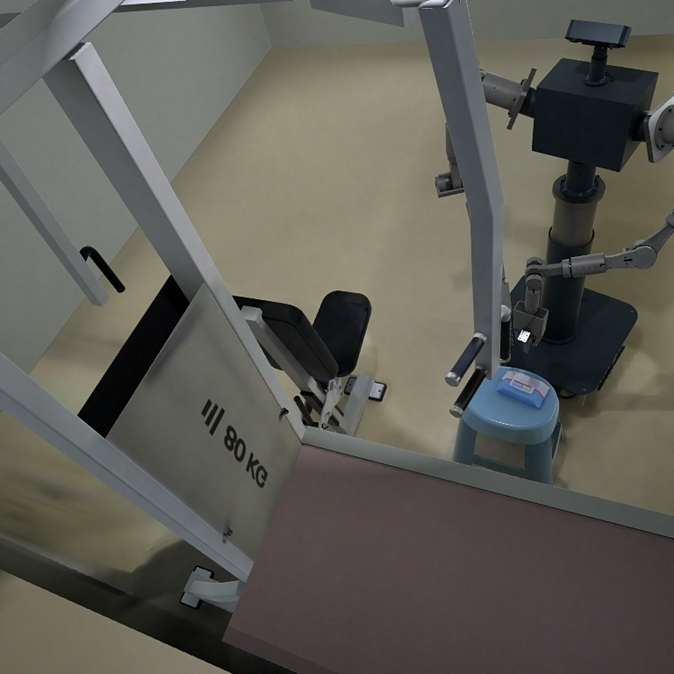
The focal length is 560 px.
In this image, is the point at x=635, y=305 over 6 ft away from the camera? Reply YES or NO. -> YES
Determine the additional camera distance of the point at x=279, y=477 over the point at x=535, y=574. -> 4.5 ft
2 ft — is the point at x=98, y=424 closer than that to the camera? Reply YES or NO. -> NO
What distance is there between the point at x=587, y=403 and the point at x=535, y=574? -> 7.1 ft
